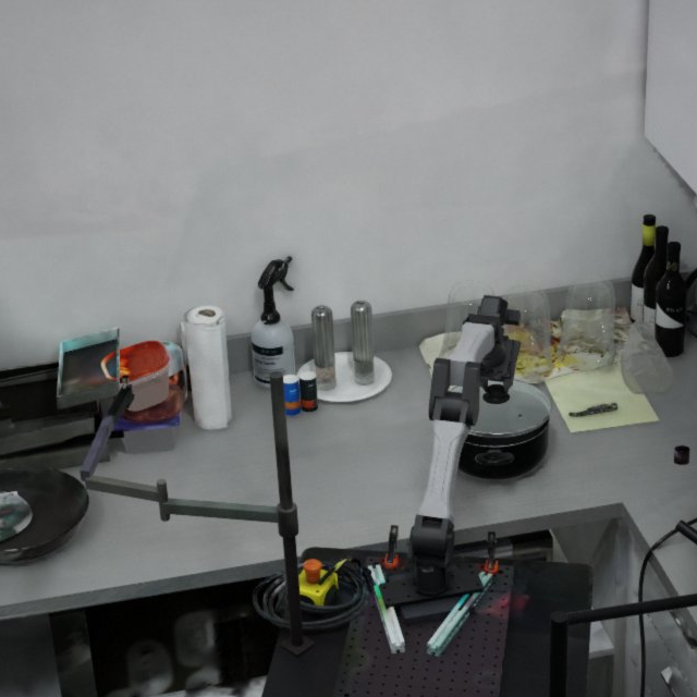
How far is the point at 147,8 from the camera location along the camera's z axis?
13.537 feet

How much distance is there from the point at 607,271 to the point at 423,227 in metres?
0.508

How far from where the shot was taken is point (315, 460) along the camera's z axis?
4.262 metres

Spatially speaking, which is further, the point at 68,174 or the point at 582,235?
the point at 582,235

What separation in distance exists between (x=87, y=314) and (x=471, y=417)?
1149 millimetres

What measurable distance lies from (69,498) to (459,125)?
1.247 meters

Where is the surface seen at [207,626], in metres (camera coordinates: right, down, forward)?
(-0.309, 0.610, 4.155)

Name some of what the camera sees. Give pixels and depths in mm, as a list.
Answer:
- cabinet door (684, 56): 4188 mm
- yellow paper (589, 390): 4461 mm
- black frying pan (45, 486): 4178 mm

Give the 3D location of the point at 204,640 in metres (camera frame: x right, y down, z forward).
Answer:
(-0.318, 0.644, 4.172)

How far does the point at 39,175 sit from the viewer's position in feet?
13.987

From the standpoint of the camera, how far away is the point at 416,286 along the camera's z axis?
181.77 inches

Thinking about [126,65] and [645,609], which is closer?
[645,609]

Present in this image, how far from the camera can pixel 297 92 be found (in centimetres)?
429.8

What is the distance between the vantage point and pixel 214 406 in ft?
14.300

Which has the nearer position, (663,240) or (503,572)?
(503,572)

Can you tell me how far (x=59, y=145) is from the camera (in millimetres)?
4238

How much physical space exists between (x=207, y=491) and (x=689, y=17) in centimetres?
148.0

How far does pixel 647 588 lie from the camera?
13.350 ft
